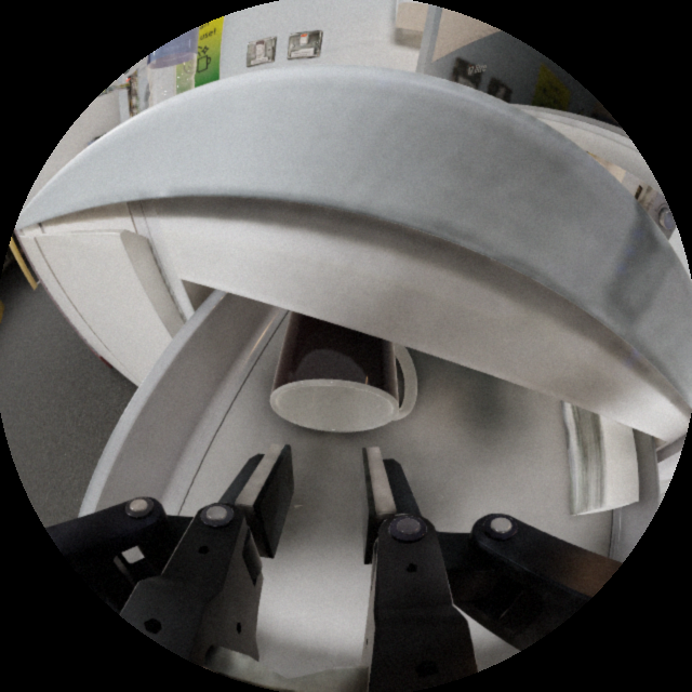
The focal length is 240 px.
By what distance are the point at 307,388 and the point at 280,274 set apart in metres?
0.105

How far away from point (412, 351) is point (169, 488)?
248mm

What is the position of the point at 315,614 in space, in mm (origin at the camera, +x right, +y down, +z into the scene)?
(-21, 184, 91)

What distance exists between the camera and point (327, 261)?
9.5 centimetres

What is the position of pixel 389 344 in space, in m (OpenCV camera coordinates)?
(0.028, -0.001, 0.152)

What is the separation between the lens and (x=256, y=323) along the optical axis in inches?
8.53

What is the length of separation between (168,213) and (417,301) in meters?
0.137

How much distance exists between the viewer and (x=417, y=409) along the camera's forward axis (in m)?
0.199

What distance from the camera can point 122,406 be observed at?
757 mm

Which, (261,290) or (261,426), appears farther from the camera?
(261,426)

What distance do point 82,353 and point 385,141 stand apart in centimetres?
180.9

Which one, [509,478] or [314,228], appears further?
[509,478]

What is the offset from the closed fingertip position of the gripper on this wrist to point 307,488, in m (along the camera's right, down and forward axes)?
(-0.020, 0.055, 0.069)

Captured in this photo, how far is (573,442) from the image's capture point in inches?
6.82

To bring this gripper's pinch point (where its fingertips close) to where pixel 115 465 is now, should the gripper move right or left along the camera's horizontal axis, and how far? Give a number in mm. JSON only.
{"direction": "left", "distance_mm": 123}

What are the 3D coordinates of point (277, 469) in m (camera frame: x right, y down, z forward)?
(-0.020, 0.036, 0.063)

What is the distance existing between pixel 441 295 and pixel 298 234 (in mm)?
62

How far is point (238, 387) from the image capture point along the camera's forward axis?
0.628ft

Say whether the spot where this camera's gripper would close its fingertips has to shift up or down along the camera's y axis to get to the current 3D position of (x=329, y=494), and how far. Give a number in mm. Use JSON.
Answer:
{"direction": "down", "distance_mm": 60}

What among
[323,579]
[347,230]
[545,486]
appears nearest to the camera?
[347,230]

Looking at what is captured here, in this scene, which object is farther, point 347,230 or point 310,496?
point 310,496

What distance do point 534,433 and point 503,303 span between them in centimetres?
20.7

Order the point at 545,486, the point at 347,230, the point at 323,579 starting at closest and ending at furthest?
the point at 347,230 < the point at 323,579 < the point at 545,486

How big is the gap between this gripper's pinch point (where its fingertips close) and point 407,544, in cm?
5.4

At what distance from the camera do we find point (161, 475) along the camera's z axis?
0.118m

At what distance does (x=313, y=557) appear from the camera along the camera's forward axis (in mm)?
120

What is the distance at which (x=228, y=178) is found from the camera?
53mm
